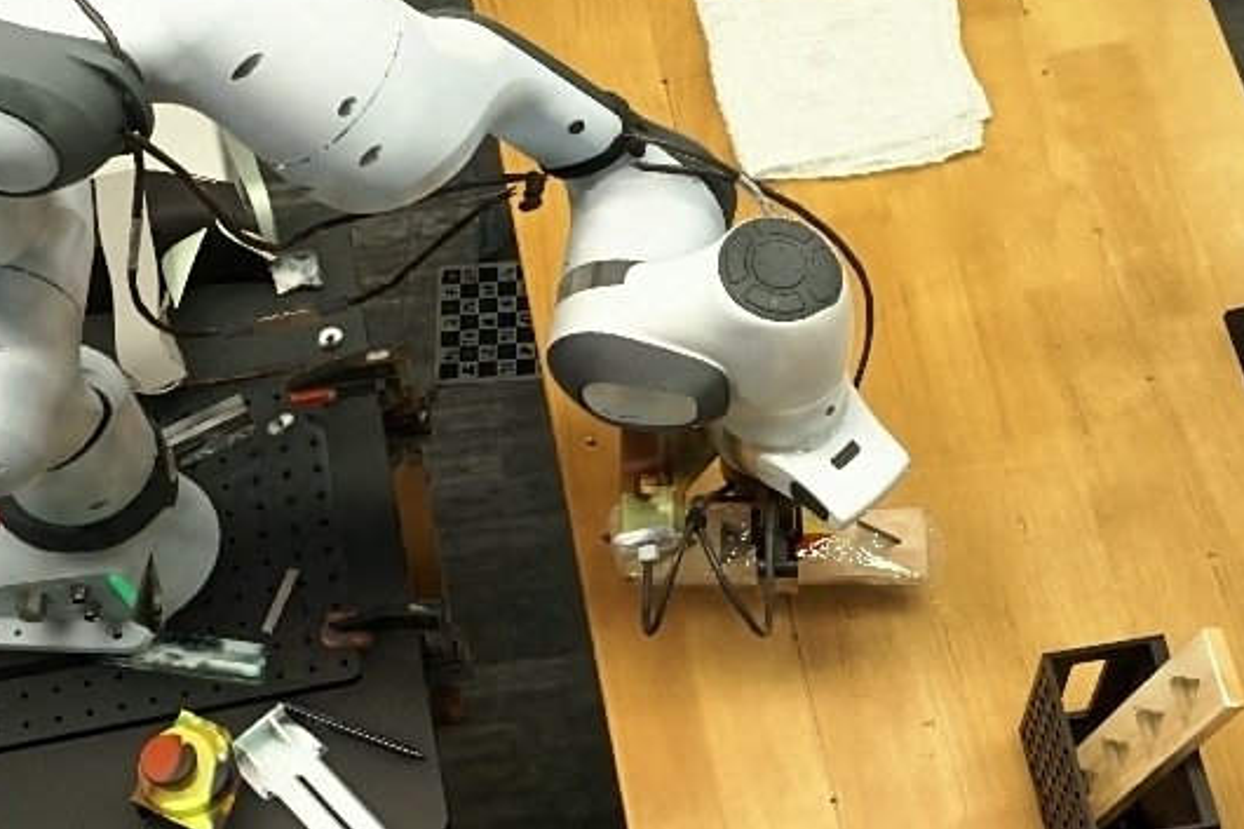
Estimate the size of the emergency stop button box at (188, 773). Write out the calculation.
Real size ≈ 8.1 cm
Edge pixels: (175, 821), (204, 721)
Size in pixels = √((204 - 175)² + (821 - 721)²) = 104 px
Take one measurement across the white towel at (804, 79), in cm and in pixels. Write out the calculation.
Real size ≈ 20.5 cm
Edge pixels: (716, 100), (959, 43)
Size in pixels = √((959 - 716)² + (100 - 43)²) = 250 px
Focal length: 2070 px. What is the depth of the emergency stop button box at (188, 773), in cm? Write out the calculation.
Depth = focal length × real size / size in pixels = 2070 × 8.1 / 104 = 161.2 cm
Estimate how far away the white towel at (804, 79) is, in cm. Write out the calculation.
Depth = focal length × real size / size in pixels = 2070 × 20.5 / 250 = 169.7 cm
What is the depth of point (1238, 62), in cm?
273.6
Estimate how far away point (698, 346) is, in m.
1.18
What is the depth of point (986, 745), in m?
1.45
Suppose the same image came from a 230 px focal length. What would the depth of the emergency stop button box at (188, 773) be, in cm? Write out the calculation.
Depth = focal length × real size / size in pixels = 230 × 8.1 / 104 = 17.9 cm
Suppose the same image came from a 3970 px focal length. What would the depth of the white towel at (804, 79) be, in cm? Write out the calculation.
Depth = focal length × real size / size in pixels = 3970 × 20.5 / 250 = 325.5 cm
